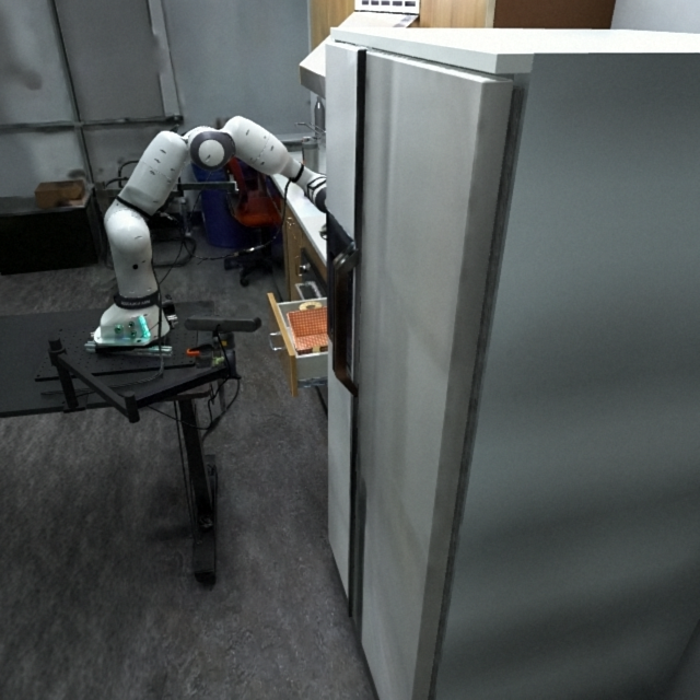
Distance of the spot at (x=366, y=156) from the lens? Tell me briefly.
110.8 centimetres or so.
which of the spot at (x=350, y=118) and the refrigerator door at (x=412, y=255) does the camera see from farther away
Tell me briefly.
The spot at (x=350, y=118), I'd say.
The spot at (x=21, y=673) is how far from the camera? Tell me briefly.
Estimated at 179.8 centimetres.
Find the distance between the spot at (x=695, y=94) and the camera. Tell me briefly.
About 74.3 centimetres from the camera.
